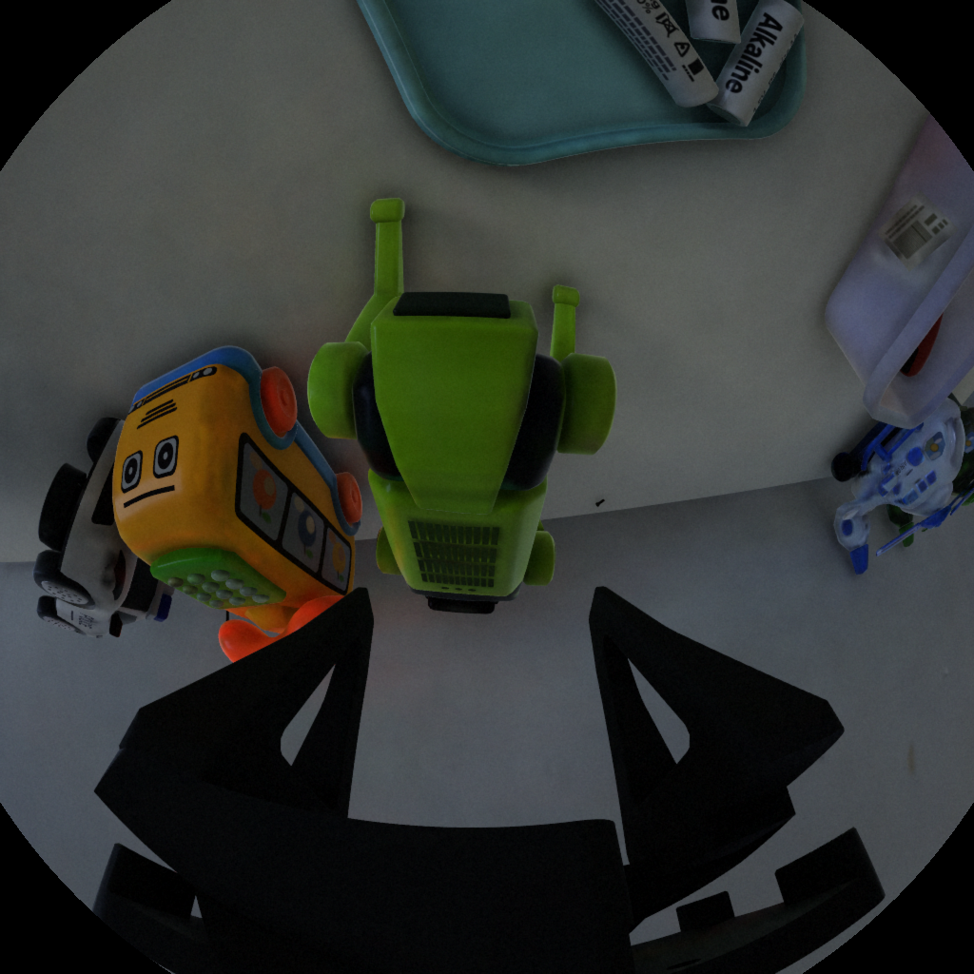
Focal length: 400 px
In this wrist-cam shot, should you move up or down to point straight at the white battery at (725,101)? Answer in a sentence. The gripper, to aim squarely at the white battery at (725,101), must move in the image up.
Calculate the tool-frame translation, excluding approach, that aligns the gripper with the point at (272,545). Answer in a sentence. The lateral and vertical move bringing the gripper in line with the point at (272,545) is 68 millimetres to the left and 13 millimetres up.
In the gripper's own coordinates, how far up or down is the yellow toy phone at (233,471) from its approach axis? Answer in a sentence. For the arm to point straight at the yellow toy phone at (233,471), its up/down shift in the gripper frame is 41 millimetres up.
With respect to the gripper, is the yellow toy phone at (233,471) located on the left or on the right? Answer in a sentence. The yellow toy phone at (233,471) is positioned to the gripper's left.
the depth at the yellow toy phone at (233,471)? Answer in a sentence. The depth of the yellow toy phone at (233,471) is 101 millimetres.
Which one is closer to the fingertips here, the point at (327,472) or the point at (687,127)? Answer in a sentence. Between the point at (327,472) and the point at (687,127), the end effector is closest to the point at (327,472).
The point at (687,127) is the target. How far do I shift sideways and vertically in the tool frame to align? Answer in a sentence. The in-plane displacement from the gripper axis to the point at (687,127) amounts to 59 millimetres to the right and 142 millimetres up.
